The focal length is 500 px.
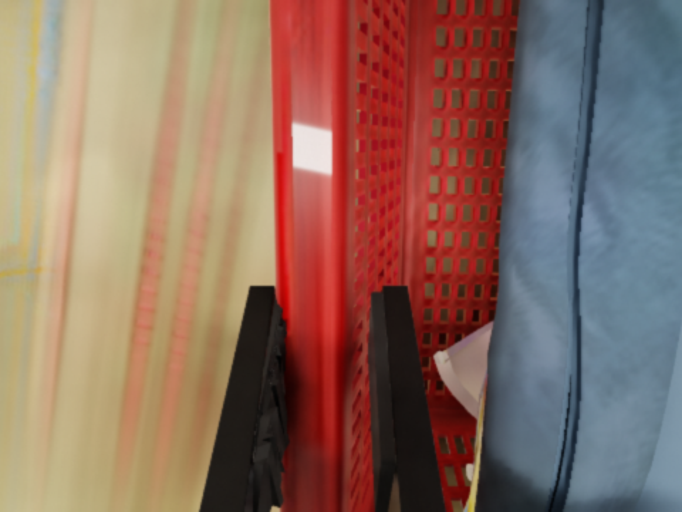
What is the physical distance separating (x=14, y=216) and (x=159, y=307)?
7.4cm

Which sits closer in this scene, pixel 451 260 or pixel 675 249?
pixel 675 249

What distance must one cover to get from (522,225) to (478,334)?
103mm

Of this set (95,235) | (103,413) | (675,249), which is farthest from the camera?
(103,413)

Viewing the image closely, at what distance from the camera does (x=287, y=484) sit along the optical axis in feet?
0.45

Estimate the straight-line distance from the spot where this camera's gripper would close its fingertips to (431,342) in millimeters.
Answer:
105

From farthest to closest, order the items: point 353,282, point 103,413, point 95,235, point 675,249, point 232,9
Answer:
point 103,413
point 95,235
point 232,9
point 353,282
point 675,249

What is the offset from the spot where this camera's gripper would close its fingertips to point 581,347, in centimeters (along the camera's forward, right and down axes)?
(-3.4, 5.4, 0.1)

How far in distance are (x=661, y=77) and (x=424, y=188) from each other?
12.1 centimetres

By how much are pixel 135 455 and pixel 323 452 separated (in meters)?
0.16

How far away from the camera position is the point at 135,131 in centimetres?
21.4

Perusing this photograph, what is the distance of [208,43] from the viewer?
0.21m

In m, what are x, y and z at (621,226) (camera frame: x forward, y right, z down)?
(0.102, 0.057, -0.006)

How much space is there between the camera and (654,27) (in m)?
0.09

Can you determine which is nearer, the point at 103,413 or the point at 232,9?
the point at 232,9

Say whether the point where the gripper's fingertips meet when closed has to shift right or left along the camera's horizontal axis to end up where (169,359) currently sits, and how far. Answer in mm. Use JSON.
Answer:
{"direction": "left", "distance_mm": 78}

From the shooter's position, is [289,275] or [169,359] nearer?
[289,275]

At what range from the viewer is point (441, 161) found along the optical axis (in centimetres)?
21.1

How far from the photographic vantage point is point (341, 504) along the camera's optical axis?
0.14 meters

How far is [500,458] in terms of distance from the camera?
0.12m

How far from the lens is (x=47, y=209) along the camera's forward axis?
0.22 metres

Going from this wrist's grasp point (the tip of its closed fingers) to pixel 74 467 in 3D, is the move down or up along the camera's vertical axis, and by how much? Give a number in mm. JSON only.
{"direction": "down", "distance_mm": 87}

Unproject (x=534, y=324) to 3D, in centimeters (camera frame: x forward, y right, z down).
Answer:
(10.9, 4.2, 1.5)

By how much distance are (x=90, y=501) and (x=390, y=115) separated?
0.793 feet

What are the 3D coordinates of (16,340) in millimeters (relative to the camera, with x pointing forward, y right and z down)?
(236, -153, 40)

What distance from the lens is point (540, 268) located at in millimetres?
107

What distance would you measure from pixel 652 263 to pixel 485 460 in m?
0.06
